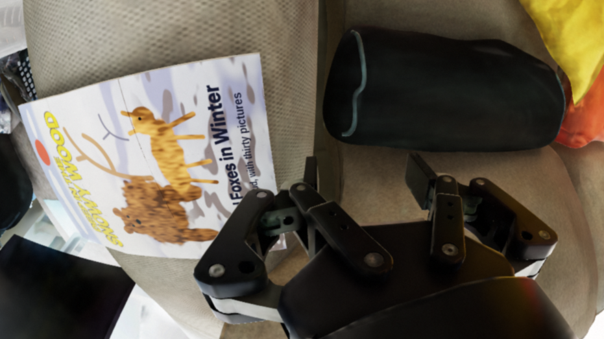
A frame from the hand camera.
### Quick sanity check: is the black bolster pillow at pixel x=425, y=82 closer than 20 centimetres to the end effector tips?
Yes.

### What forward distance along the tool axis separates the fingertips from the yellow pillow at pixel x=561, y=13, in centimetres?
14.7 centimetres.

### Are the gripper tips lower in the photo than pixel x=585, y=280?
No.

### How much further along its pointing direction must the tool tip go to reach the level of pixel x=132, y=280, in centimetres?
1.8 centimetres.

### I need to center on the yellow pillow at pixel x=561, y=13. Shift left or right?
Right.

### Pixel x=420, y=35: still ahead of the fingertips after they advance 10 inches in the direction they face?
No.

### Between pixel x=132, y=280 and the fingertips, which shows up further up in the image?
The fingertips.

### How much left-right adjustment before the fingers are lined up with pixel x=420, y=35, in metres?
0.113 metres to the right.

